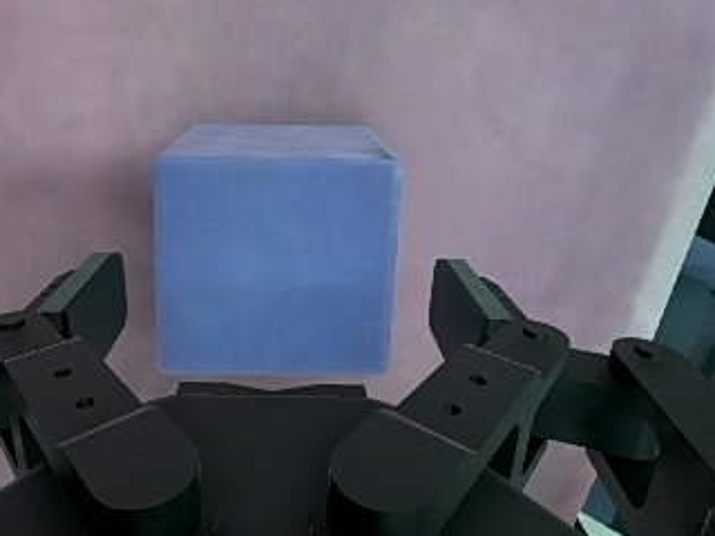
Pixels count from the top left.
The displacement from the fingertips to point (709, 284) in the end-effector frame is 329 millimetres to the right, 111 millimetres down and 237 millimetres forward.
